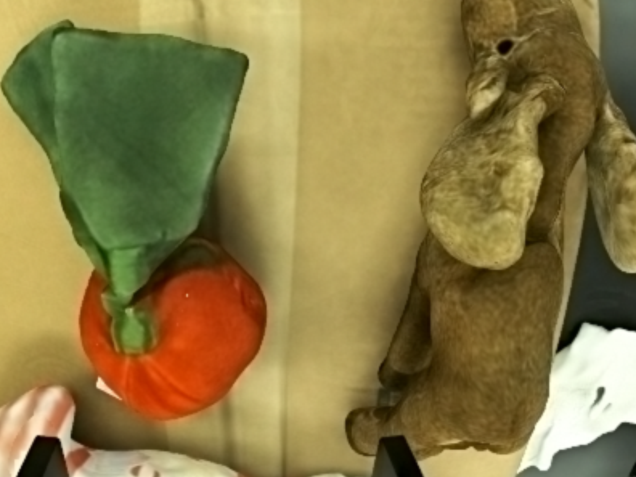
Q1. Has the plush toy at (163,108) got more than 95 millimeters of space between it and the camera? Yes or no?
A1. yes

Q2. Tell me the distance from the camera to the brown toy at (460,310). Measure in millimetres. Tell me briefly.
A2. Looks like 177 millimeters.

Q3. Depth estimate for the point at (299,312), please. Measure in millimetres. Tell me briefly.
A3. Around 248 millimeters.

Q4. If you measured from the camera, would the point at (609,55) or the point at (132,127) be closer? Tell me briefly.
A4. I'd say the point at (132,127).

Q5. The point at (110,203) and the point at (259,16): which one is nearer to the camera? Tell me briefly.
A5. The point at (110,203) is in front.

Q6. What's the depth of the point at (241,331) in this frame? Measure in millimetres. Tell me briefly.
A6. About 196 millimeters.

